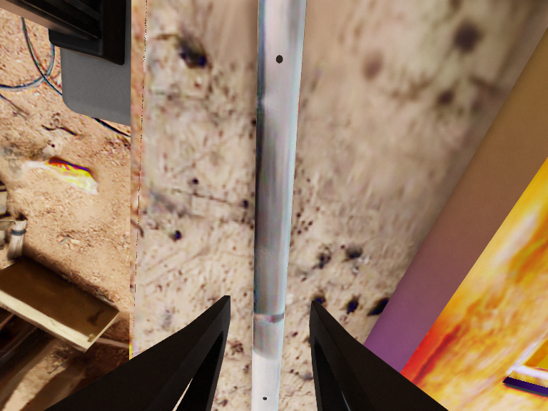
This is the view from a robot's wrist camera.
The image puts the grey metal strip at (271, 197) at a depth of 10.5 cm.
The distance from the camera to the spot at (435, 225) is 11.4 cm.
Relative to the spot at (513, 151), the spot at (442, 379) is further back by 2.1 cm.
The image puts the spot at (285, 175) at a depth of 10.3 cm.
